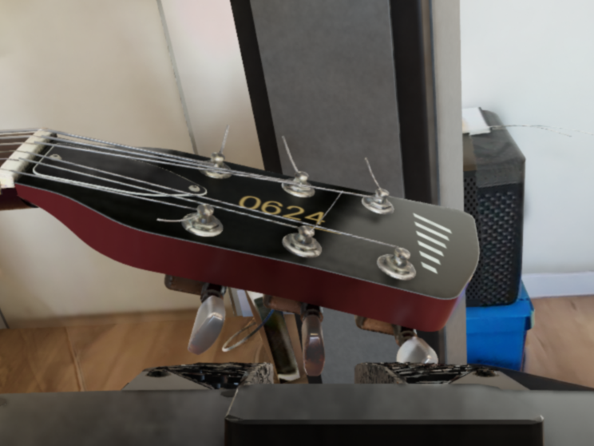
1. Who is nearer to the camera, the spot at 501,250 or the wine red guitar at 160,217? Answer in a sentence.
The wine red guitar at 160,217 is closer to the camera.
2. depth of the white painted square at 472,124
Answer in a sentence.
I'd say 115.5 cm.
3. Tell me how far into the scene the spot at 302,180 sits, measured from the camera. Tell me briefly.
24.0 cm or so.
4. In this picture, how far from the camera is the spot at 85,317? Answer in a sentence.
Its depth is about 167.7 cm.
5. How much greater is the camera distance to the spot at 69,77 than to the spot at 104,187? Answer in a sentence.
It's 111.7 cm farther away.
